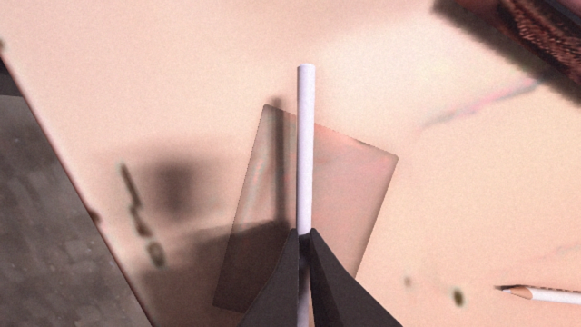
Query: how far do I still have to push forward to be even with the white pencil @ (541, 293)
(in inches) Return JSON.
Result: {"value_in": 0.2}
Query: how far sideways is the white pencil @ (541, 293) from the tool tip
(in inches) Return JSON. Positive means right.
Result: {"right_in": 6.4}
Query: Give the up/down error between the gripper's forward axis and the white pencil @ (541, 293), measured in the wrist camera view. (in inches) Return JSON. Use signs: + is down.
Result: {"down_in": 2.3}
